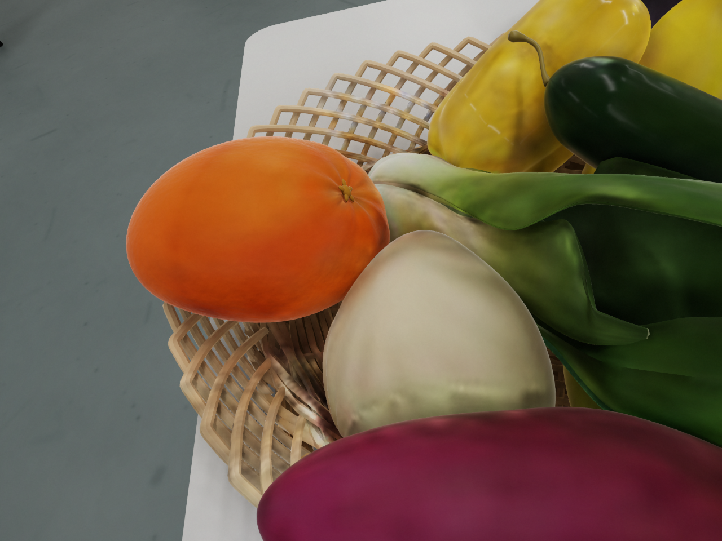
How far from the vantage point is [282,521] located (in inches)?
2.73

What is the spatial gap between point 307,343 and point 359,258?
64 mm

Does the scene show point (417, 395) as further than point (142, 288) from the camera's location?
No

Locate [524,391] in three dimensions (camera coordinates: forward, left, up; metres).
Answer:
(0.094, -0.038, -0.028)

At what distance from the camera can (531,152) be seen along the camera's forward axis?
0.160 meters

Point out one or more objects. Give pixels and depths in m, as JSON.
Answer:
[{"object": "orange fruit", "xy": [246, 253], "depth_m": 0.108}]

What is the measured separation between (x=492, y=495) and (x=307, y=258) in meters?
0.072

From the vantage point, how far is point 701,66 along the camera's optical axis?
0.519 ft

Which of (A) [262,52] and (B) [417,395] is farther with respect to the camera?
(A) [262,52]

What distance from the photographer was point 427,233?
120 millimetres

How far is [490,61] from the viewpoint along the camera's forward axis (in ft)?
0.535

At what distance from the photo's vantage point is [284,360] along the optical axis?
169 mm

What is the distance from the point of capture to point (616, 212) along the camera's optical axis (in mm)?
144

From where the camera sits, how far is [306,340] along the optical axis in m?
0.179

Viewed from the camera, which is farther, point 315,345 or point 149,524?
point 149,524

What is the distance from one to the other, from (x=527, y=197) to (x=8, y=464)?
132.5cm

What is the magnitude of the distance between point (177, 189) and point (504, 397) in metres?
0.100

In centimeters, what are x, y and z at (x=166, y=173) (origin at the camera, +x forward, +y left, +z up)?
(12.3, 5.9, 2.9)
